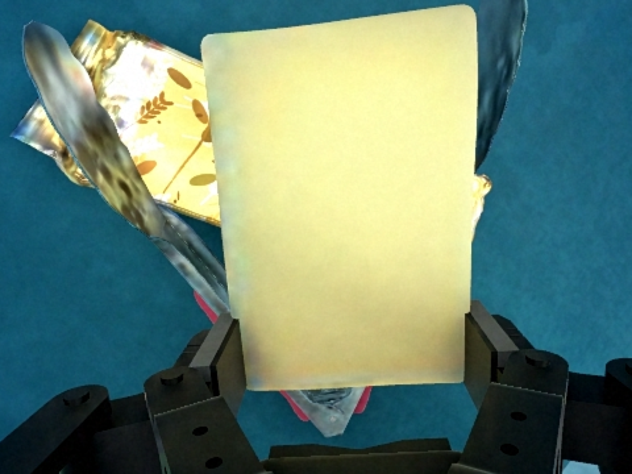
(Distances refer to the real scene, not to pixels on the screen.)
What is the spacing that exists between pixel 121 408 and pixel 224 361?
0.026 meters

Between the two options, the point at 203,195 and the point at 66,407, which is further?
the point at 203,195

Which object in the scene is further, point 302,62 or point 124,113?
point 124,113

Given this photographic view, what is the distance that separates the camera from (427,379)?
141 mm

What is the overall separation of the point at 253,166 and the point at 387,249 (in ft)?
0.138

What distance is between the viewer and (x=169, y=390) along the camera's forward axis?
4.09 inches

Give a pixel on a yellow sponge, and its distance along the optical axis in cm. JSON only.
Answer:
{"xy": [365, 242], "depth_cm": 13.2}

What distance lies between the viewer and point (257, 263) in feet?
0.450

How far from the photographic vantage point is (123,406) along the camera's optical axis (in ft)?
0.356

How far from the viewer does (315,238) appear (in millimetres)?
133

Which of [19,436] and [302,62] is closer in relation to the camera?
[19,436]

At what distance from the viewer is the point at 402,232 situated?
0.427 feet

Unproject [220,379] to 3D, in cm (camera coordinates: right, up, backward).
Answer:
(-2.3, -3.4, -11.8)

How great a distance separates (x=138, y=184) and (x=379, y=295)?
0.094 m

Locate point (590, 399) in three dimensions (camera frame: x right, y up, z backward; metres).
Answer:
(0.056, -0.033, -0.098)

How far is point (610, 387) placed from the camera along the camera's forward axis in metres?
0.097

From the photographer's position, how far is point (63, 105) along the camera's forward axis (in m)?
0.142

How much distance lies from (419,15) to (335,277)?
7.0 centimetres
